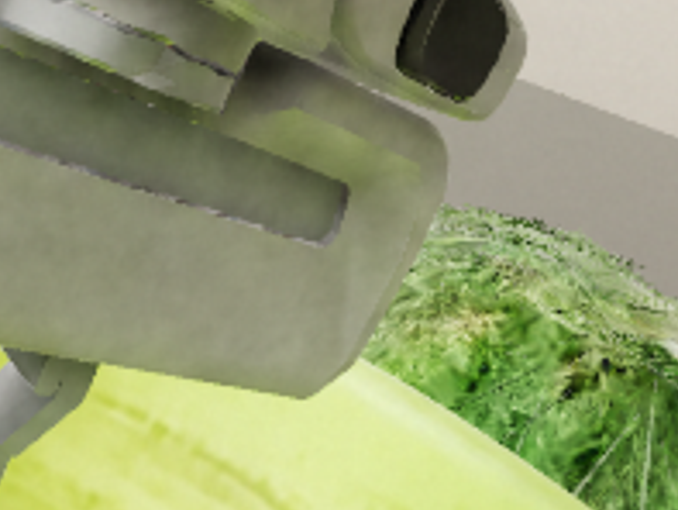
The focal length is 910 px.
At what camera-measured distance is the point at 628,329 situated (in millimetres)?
853

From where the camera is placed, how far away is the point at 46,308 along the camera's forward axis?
0.17m

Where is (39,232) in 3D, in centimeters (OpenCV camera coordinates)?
(-5.5, -0.4, 16.0)

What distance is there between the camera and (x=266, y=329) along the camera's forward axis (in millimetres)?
211

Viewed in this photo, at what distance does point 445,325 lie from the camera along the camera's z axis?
0.71 m

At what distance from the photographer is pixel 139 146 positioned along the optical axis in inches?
6.73

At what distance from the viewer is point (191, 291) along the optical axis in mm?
191

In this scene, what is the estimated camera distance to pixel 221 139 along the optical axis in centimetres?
18.4

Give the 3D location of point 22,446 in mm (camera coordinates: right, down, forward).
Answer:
(-69, 42, 189)

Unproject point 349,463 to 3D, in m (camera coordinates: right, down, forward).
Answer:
(0.001, 0.090, 0.405)

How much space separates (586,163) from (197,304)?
1912mm

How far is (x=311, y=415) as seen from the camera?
41.9cm

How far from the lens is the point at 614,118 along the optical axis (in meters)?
2.02
